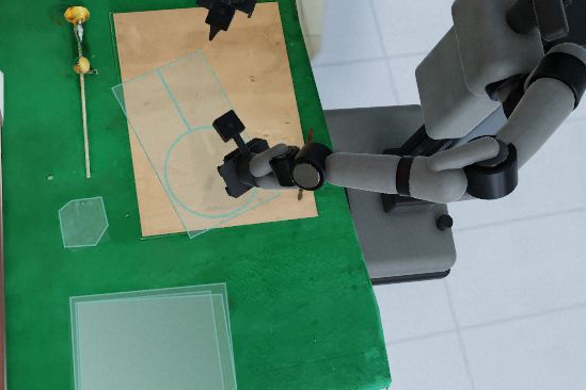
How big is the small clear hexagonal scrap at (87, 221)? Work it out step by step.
Physical span ≈ 8.7 cm
Edge pixels: (60, 226), (107, 219)
Apparent span = √((107 - 60)² + (226 - 219)²) = 48 px
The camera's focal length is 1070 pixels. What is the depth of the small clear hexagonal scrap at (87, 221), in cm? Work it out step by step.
Distance from the camera = focal length · physical span / apparent span = 1070 · 8.7 / 48 = 193.9 cm
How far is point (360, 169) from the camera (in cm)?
169.6
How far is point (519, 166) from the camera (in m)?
1.669
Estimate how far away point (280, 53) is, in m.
2.180
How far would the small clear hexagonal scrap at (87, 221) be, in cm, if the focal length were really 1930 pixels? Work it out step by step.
Distance from the camera = focal length · physical span / apparent span = 1930 · 8.7 / 48 = 349.8 cm
